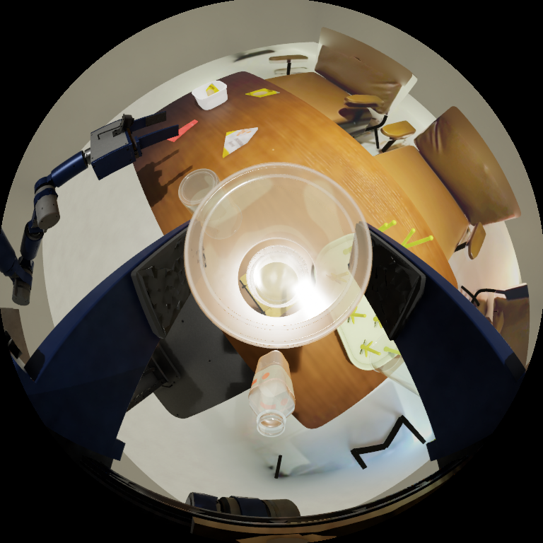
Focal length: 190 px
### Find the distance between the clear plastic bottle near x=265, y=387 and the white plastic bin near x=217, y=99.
78.5 centimetres

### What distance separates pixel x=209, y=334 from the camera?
62.5 centimetres

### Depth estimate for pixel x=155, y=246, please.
5.3 centimetres

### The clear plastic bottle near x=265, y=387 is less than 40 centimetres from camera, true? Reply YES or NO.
YES

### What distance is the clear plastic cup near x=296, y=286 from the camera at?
6.2 centimetres

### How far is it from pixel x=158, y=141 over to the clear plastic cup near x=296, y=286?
40.7 centimetres

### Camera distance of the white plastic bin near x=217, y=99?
43.1 centimetres

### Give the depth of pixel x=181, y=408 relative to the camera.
59.0 centimetres

